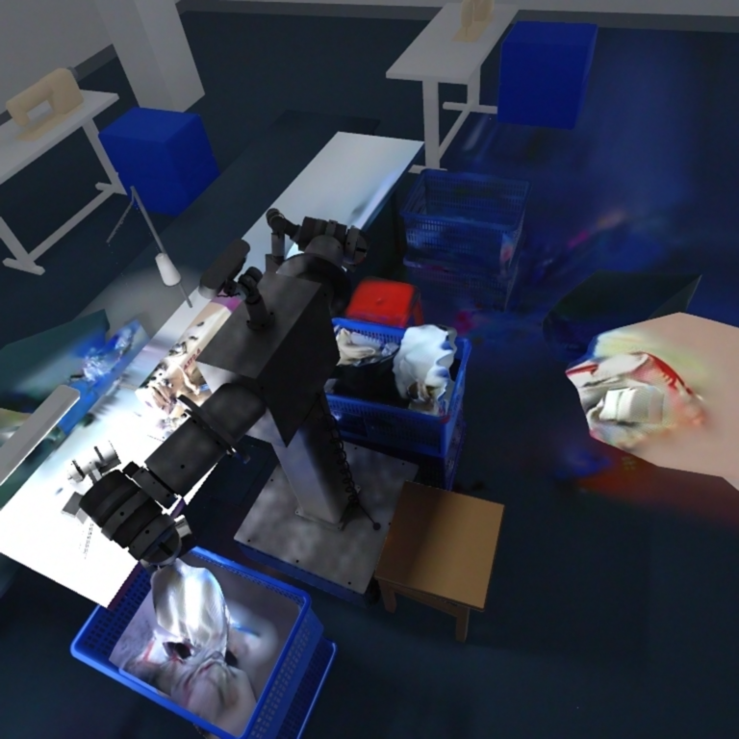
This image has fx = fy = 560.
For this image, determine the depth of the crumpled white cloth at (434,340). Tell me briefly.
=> Somewhere near 2.23 m.
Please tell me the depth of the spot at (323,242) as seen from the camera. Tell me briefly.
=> About 1.64 m.
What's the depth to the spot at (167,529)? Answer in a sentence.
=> The camera is 1.21 m from the spot at (167,529).
